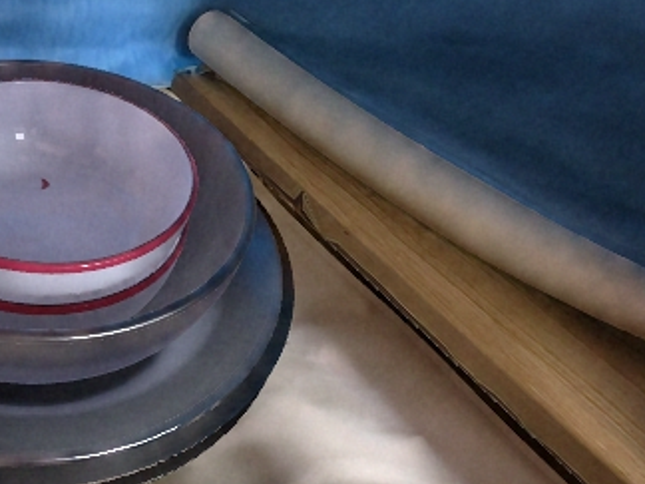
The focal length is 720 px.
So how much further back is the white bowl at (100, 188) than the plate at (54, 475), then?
68 millimeters
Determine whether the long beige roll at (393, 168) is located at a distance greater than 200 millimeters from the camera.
Yep
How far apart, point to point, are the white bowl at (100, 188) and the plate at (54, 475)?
101 millimeters
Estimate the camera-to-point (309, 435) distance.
247 millimeters
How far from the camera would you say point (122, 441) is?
176 millimeters
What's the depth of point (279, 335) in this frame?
222 millimeters
